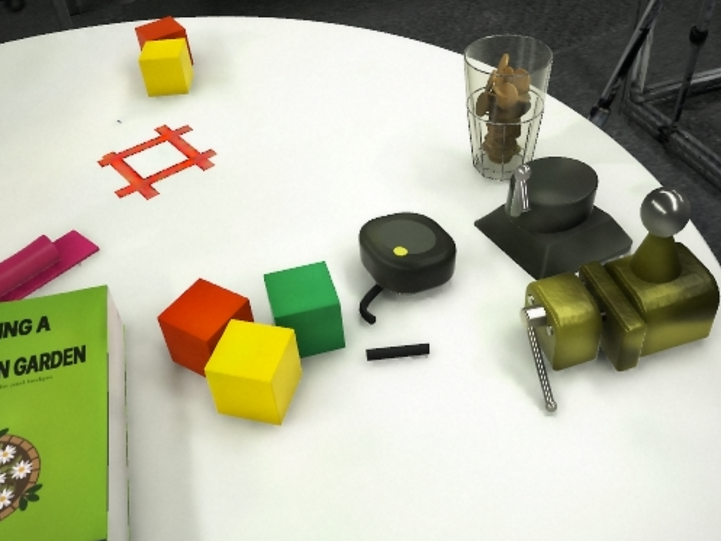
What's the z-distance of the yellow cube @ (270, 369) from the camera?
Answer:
The yellow cube @ (270, 369) appears at a camera distance of 51.0 centimetres.
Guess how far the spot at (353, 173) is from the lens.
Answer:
The spot at (353, 173) has a depth from the camera of 75.9 centimetres.
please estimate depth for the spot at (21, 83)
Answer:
The depth of the spot at (21, 83) is 96.5 centimetres.
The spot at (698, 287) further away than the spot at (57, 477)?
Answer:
yes
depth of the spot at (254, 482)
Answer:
The spot at (254, 482) has a depth from the camera of 50.2 centimetres.
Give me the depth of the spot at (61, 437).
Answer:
Looking through the camera, the spot at (61, 437) is about 48.4 centimetres away.
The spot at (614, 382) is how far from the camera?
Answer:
By my estimate, the spot at (614, 382) is 54.5 centimetres from the camera.
